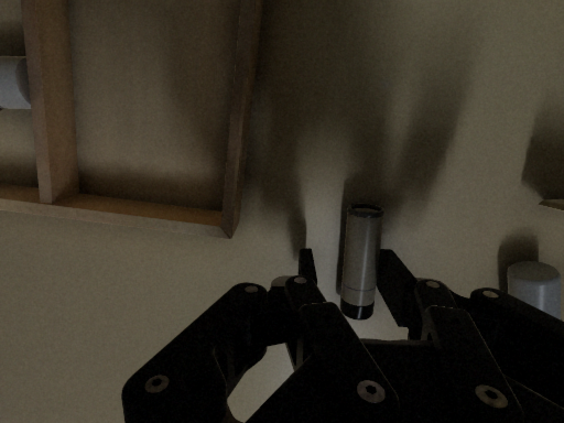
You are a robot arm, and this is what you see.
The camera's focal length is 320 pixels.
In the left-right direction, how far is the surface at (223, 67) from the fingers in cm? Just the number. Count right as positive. -6.1
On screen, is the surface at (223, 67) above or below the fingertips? above
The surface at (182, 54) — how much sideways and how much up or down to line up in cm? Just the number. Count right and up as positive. [-7.9, +10.3]
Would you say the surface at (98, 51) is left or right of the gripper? left
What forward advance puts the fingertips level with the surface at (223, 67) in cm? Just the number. 0.5
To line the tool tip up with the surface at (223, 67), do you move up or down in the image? up
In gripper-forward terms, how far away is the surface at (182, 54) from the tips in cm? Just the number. 0.5
